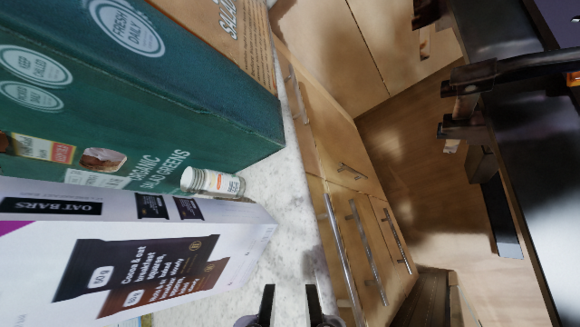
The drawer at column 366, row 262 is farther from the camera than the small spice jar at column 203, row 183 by 0.114 metres.
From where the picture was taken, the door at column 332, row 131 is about 0.635 metres away.
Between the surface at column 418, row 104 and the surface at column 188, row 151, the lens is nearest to the surface at column 188, row 151.
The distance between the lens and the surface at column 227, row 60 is 0.262 metres.
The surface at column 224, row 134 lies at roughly 0.257 metres from the camera.
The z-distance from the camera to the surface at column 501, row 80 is 0.143 metres.
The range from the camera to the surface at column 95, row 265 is 0.145 metres.
